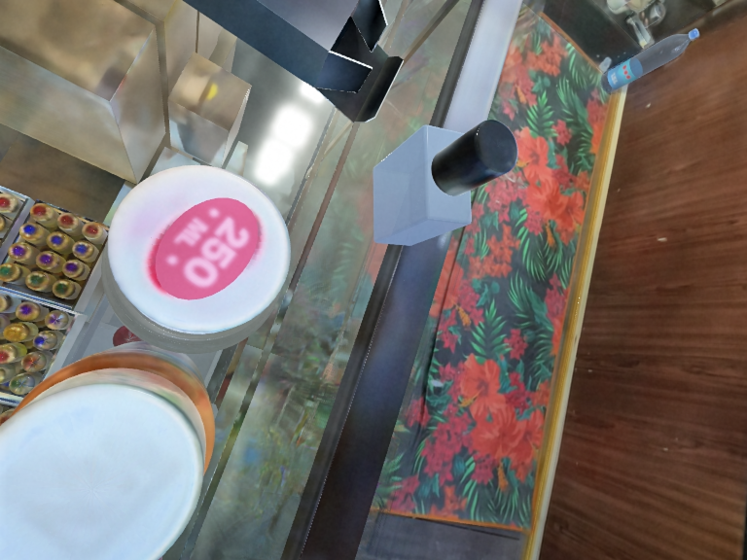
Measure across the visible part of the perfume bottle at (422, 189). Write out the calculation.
Actual span ~ 6.4 cm
Edges: (422, 126), (422, 240)
Apparent span = 240 - 126 = 114 px
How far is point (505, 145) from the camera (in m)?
0.17
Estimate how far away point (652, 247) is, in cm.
149.2
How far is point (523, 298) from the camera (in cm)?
156.9
